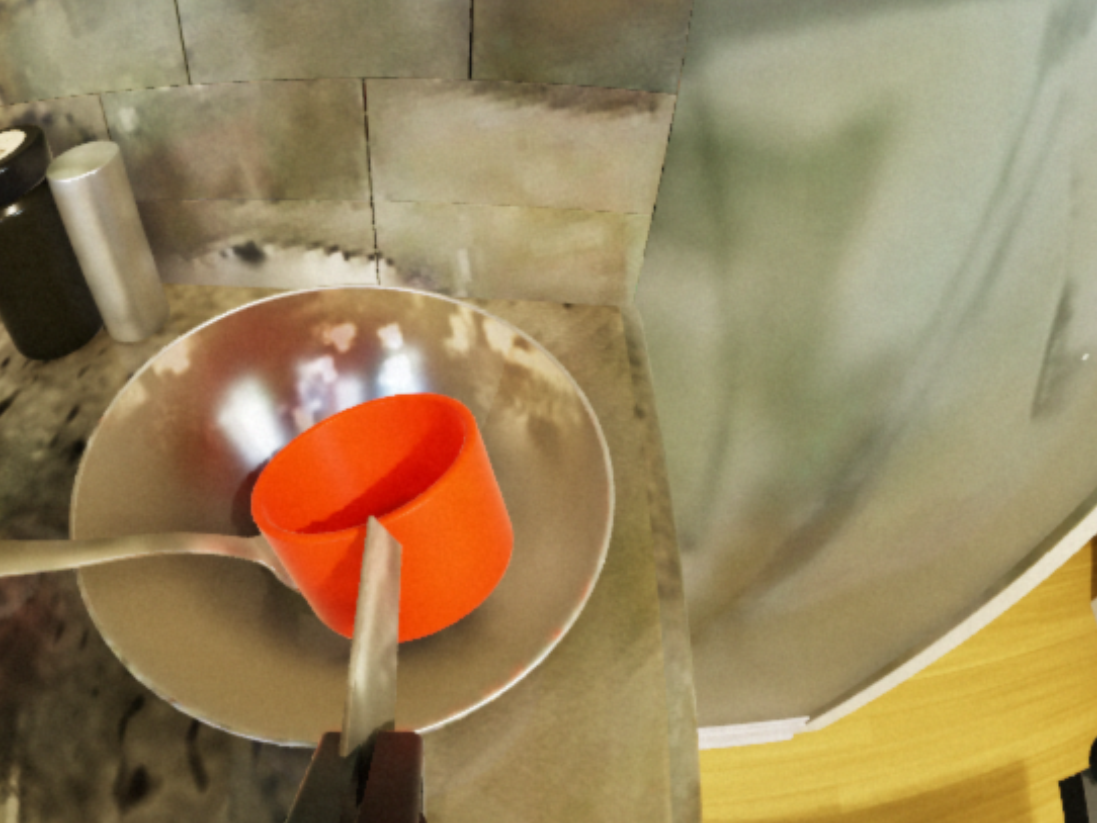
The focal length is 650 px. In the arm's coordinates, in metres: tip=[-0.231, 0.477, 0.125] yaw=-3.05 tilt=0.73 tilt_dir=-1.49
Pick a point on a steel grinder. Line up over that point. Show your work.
Steel grinder: at (106, 247)
Spot straight below the gripper: (403, 813)
Gap right in the picture ~ -0.115 m
Gap up in the picture ~ 0.164 m
Picture right, in the arm's axes = (cos(yaw), sin(yaw)) = (cos(-3.05), sin(-3.05)) = (-0.996, -0.091)
Picture up, in the arm's axes = (-sin(yaw), cos(yaw)) = (0.091, -0.996)
Move = gap right * picture right + gap up * picture up = -0.115 * (-0.996, -0.091) + 0.164 * (0.091, -0.996) = (0.129, -0.153) m
Goal = tip + move = (-0.231, 0.477) + (0.129, -0.153) = (-0.102, 0.324) m
Length of the move = sqrt(0.129**2 + (-0.153)**2) = 0.200 m
Already lined up (within 0.02 m)? 0.200 >= 0.02, so no
